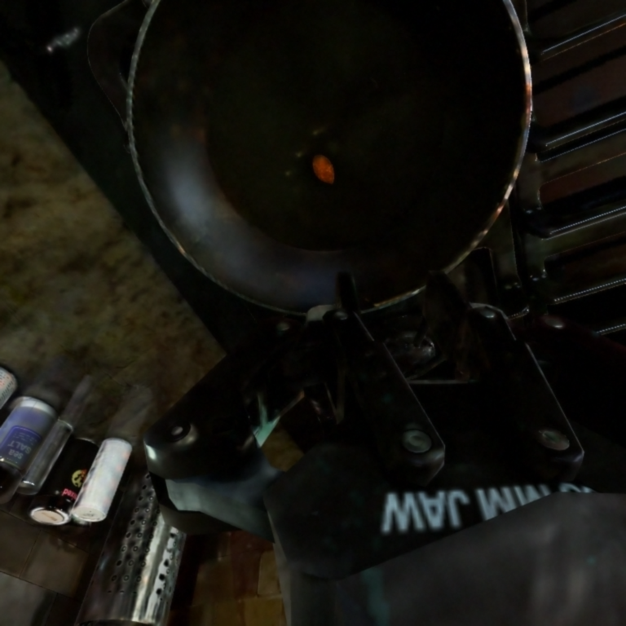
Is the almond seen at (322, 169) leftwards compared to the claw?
yes
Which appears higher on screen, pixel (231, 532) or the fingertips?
the fingertips
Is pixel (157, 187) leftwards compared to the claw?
yes
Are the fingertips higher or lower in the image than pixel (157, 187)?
lower
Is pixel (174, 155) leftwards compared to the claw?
yes
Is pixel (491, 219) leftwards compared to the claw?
no
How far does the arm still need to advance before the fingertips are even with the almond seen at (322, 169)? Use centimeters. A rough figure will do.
9 cm
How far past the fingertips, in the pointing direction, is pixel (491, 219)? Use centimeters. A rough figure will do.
7 cm
